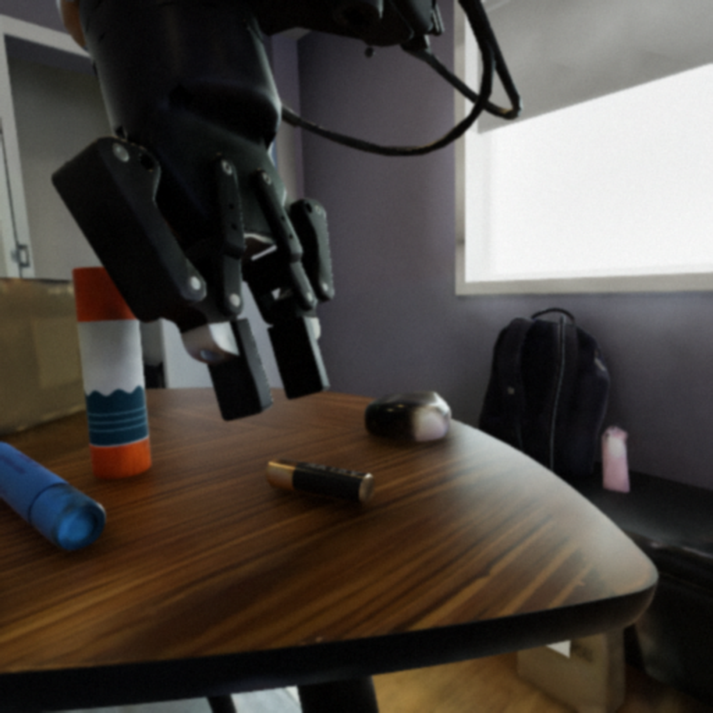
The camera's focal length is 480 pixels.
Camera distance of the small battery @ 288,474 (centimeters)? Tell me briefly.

About 20.8 cm.

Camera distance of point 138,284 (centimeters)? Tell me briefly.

About 16.9 cm.

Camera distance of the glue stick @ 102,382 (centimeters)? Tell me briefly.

About 23.2 cm.

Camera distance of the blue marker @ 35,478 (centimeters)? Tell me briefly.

About 19.5 cm.

